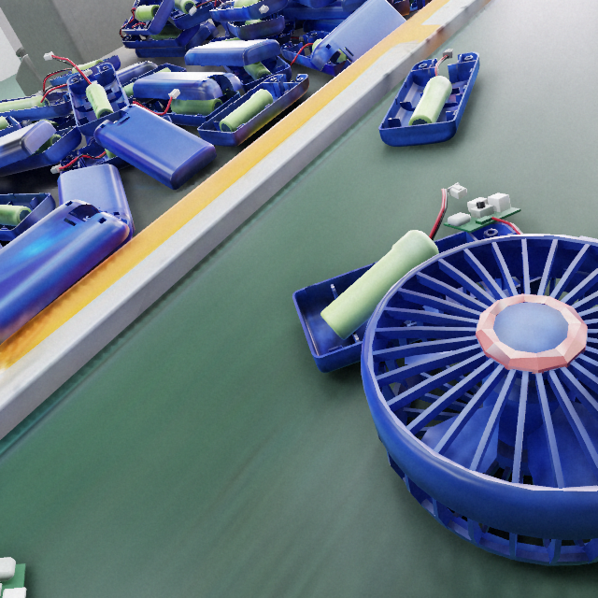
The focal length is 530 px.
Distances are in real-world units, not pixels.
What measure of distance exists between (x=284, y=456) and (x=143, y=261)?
0.134 metres

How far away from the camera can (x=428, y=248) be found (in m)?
0.192

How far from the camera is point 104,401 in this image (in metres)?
0.217

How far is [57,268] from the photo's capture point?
25.3 centimetres

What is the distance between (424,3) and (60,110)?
0.327m

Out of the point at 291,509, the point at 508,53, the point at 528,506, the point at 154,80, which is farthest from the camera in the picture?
the point at 154,80

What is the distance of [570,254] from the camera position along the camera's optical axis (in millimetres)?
160

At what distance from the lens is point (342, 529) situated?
154mm

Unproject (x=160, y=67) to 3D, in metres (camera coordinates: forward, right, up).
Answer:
(0.523, -0.136, 0.227)

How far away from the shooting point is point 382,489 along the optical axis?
0.159 meters

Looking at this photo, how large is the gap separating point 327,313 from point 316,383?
2.6cm

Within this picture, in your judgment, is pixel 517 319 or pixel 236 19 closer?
pixel 517 319

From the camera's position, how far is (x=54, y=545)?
174 mm

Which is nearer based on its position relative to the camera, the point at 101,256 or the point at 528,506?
the point at 528,506

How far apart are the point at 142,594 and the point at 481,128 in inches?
10.70

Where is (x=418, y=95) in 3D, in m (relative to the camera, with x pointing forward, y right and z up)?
(0.341, 0.076, 0.130)

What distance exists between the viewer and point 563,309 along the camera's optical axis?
132 millimetres

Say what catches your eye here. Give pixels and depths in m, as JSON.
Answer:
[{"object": "blue fan", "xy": [541, 389], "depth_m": 0.121}, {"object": "blue casing", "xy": [182, 154], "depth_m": 0.358}]
